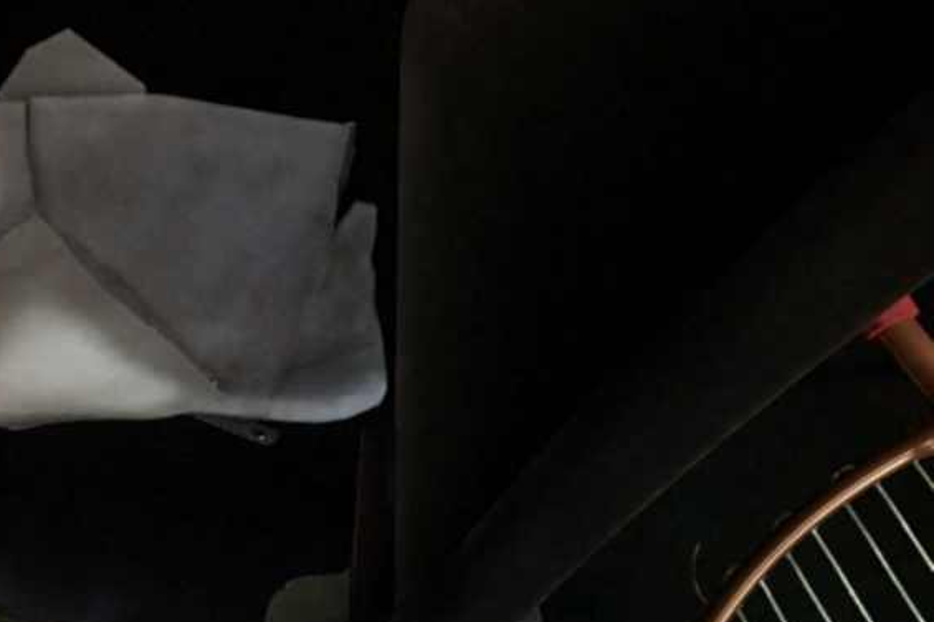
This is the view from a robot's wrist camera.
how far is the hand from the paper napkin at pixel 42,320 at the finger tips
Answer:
Approx. 0.306 m.
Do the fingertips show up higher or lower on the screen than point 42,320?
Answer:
Lower.
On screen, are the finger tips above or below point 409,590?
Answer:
Above.
